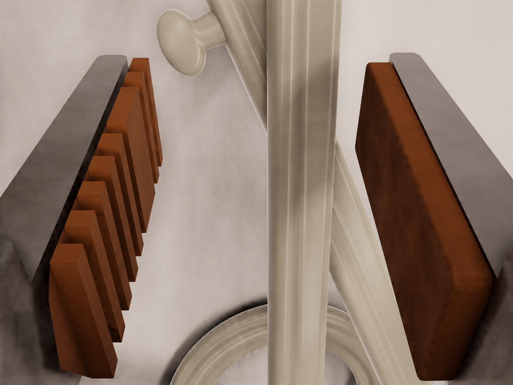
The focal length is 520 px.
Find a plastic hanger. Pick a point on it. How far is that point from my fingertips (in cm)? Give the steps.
Where the fingertips would meet: at (258, 107), depth ≈ 7.3 cm
Plastic hanger: at (314, 72), depth ≈ 7.4 cm
Forward = object depth − fingertip depth = 7.4 − 7.3 = 0.1 cm
Right of the fingertips ≈ 0.8 cm
Down from the fingertips ≈ -0.5 cm
Straight-line distance = √(forward² + right² + down²) = √(0.1² + 0.8² + (-0.5)²) = 0.9 cm
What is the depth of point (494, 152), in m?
0.13
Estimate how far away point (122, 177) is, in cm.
5.4
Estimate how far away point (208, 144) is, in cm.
11.6
